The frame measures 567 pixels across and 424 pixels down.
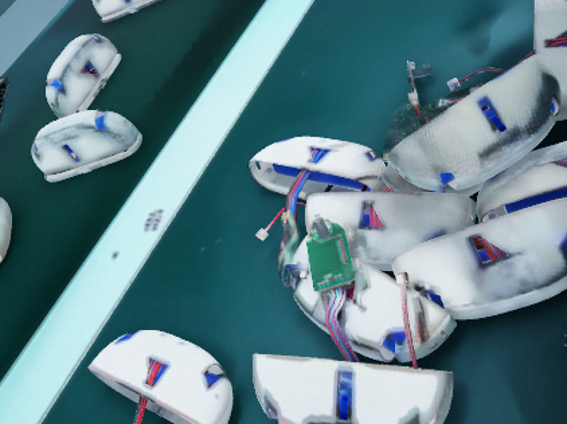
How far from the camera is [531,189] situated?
316 millimetres

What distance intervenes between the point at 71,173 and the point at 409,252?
1.055 ft

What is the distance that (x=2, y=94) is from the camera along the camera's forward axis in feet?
1.19

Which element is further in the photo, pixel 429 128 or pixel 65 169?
pixel 65 169

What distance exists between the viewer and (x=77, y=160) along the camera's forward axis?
0.52 metres

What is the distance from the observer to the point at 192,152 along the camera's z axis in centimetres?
48.6

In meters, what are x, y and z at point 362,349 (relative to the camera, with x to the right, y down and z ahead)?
(0.038, 0.067, 0.314)

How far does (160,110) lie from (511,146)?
0.31 m

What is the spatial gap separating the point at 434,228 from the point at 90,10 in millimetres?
565

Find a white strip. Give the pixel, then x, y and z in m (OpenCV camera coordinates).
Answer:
(133, 236), at (-0.109, 0.018, 0.454)

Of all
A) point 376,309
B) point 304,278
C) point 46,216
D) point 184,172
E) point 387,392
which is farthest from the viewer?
point 46,216

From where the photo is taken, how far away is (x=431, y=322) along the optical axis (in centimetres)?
30.1

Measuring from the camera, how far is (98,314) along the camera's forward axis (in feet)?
1.38

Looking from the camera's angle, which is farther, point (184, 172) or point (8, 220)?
point (8, 220)

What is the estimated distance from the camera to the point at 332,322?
1.036 ft

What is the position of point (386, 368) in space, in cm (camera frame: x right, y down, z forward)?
(4.5, 6.8, 28.3)

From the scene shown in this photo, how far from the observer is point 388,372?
0.927ft

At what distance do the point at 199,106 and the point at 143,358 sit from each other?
24.0 centimetres
